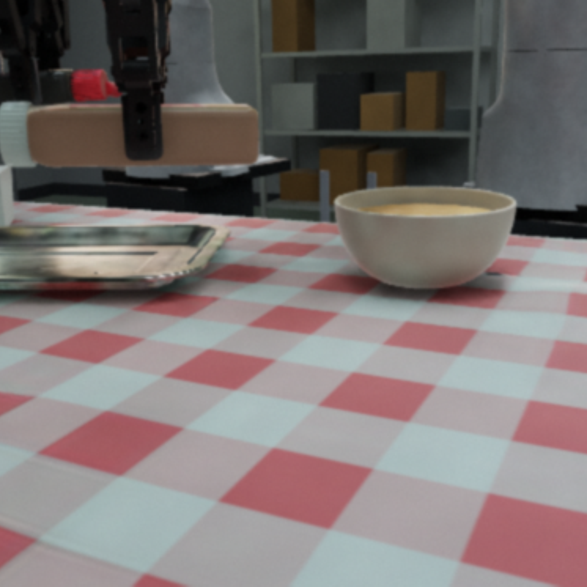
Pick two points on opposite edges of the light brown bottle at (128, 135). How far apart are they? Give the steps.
Real size ≈ 13.6 cm
Opposite edges: (27, 135), (257, 135)
Apparent size = 257 - 27 = 230 px
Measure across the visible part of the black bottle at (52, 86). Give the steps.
Real size ≈ 2.6 cm
Opposite edges: (41, 88), (73, 85)
Apparent size = sqrt((73 - 41)^2 + (88 - 85)^2) = 32 px
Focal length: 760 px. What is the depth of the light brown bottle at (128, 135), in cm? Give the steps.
Distance = focal length * real size / apparent size = 760 * 13.6 / 230 = 44.9 cm
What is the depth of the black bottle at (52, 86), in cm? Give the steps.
Distance = focal length * real size / apparent size = 760 * 2.6 / 32 = 61.8 cm
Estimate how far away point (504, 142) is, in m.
0.725
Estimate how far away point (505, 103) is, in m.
0.722
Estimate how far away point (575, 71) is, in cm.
67.2
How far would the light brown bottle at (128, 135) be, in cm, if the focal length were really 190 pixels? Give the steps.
Distance = focal length * real size / apparent size = 190 * 13.6 / 230 = 11.2 cm
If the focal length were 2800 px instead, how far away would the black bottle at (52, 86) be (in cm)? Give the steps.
Distance = focal length * real size / apparent size = 2800 * 2.6 / 32 = 227.5 cm
